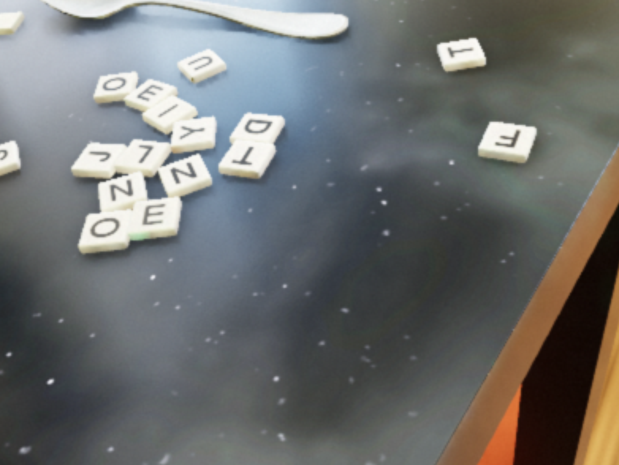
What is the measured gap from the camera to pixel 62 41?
40.9cm

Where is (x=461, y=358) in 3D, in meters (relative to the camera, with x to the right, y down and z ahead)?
(0.047, 0.039, 0.223)

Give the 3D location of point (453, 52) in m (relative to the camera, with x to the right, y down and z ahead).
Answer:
(0.066, -0.082, 0.337)

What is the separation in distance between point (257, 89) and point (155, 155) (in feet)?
0.21

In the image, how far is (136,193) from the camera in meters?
0.30

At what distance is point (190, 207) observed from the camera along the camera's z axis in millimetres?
293

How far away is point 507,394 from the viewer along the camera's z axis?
25.3 cm

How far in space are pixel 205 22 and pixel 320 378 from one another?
243mm

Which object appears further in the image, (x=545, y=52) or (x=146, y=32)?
(x=146, y=32)

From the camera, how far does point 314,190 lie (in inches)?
11.38

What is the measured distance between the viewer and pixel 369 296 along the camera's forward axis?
0.808 ft

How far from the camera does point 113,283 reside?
0.27 m

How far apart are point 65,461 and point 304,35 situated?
237mm

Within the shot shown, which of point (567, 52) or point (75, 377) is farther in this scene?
point (567, 52)

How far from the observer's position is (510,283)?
0.791 feet

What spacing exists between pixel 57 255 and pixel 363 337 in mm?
127

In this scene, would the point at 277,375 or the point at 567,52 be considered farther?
the point at 567,52
